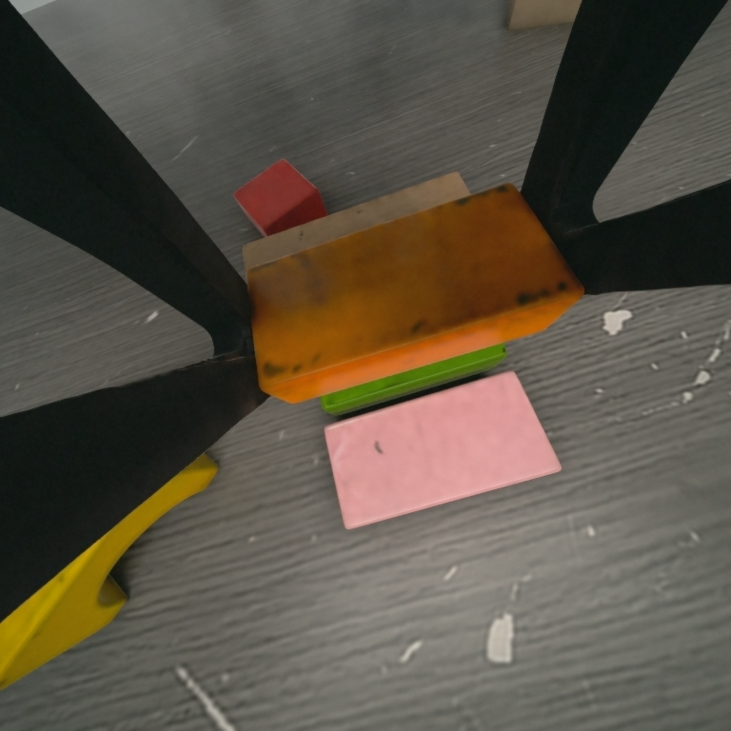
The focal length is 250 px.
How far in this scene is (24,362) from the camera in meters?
0.124

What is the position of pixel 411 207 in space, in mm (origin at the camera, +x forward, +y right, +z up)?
(79, 15, 50)

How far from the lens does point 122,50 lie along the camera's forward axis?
8.22 inches

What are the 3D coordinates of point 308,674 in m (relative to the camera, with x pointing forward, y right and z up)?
(0.073, -0.016, -0.090)

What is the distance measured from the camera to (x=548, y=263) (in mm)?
43

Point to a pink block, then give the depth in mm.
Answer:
(513, 444), 68 mm

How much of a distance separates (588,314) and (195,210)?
0.192m

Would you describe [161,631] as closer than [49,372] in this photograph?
Yes

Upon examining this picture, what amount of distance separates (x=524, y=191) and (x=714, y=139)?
0.140 m

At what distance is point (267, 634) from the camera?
7.7 cm

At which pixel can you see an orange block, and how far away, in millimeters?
(326, 322), 46 millimeters

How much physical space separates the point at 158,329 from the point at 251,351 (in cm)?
10.4

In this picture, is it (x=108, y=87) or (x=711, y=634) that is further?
(x=108, y=87)

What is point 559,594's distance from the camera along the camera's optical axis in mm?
70

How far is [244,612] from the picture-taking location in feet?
0.262

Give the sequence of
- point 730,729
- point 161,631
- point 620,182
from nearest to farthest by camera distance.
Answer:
1. point 730,729
2. point 161,631
3. point 620,182

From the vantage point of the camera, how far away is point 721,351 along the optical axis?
0.266 ft

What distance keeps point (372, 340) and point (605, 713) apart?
0.109m

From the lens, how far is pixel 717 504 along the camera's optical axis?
0.070 metres
